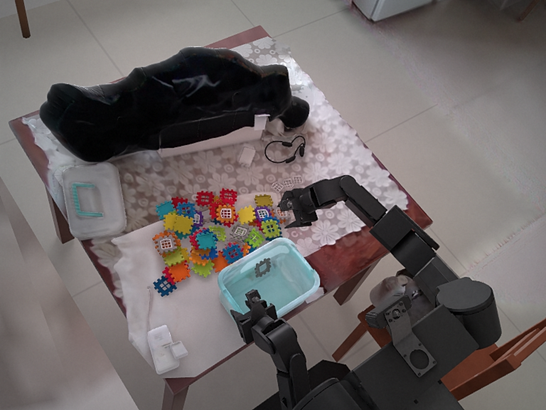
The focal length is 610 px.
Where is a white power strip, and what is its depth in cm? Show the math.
Location: (162, 337)
Edges: (158, 327), (174, 368)
Size in the image = sqrt((174 - 158)^2 + (368 - 327)^2) = 44 px
Actual size ≈ 11.7 cm
Depth = focal length * actual size / size in the image = 610 * 11.7 / 44 = 162.2 cm
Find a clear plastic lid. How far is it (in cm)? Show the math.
Location: (92, 213)
Edges: (65, 205), (122, 195)
Size in the image = sqrt((122 - 65)^2 + (205 - 195)^2) = 58 px
Actual size ≈ 16.4 cm
Depth = focal length * actual size / size in the image = 610 * 16.4 / 58 = 172.5 cm
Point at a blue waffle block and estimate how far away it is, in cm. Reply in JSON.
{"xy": [169, 290], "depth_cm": 172.7}
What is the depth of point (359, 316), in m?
2.125
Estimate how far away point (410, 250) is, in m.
1.639
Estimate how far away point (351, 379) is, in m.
1.179
